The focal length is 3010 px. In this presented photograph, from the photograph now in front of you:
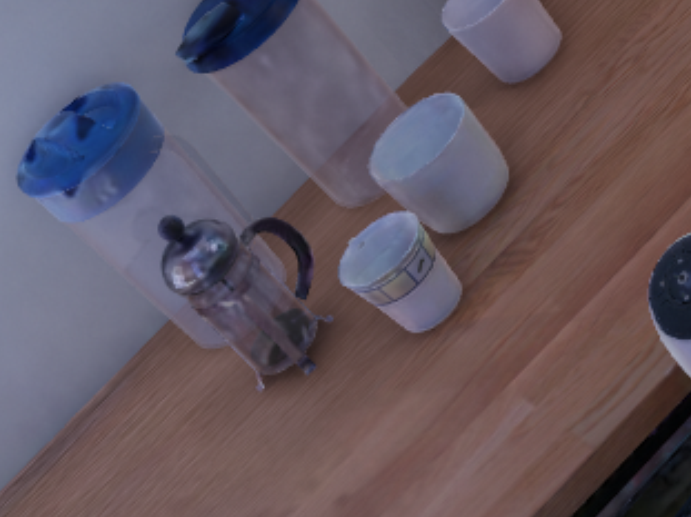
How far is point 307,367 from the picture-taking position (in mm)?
2606

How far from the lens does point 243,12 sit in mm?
2649

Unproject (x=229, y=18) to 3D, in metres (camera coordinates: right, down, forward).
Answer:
(-0.102, -0.211, 2.642)

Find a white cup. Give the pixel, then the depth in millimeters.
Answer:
[414, 289], 2495 millimeters

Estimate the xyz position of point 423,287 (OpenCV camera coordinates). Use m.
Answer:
(0.065, 0.024, 2.498)

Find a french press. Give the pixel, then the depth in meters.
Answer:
(254, 331), 2.586 meters

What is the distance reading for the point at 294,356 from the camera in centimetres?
260.4

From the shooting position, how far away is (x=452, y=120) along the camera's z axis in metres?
2.632

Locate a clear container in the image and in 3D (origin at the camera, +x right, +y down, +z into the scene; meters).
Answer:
(318,127), at (-0.024, -0.117, 2.682)

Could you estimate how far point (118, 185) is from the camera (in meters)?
2.614

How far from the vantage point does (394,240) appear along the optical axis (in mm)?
2550

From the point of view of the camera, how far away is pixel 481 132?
2581 millimetres

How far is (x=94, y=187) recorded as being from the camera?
2609 mm

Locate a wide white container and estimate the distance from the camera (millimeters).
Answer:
[438, 154], 2545 millimeters
